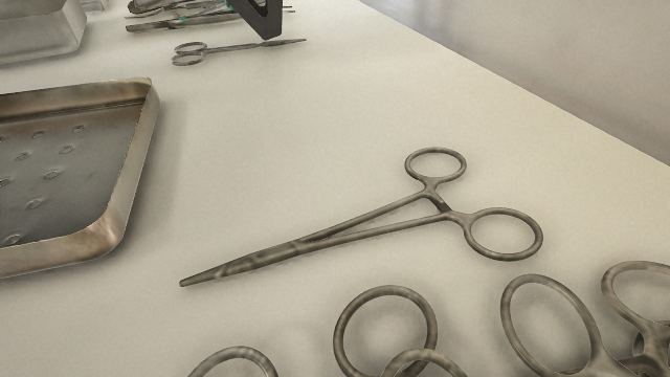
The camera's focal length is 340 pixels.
Straight-line distance, the small steel scissors near (237, 47) to the spot at pixel (83, 259): 8 in.
Of the perforated steel cassette lid near (110, 155) and the spot at pixel (444, 221), the lower depth value goes to the spot at pixel (444, 221).
Between the metal surgical instrument near (649, 360) and the spot at pixel (293, 224), the distance is 4 in.
Going straight from the spot at pixel (668, 231) to the perforated steel cassette lid near (110, 155) covers 9 in.
The spot at pixel (444, 221) and the spot at pixel (273, 17) sit about 8 in from each other.
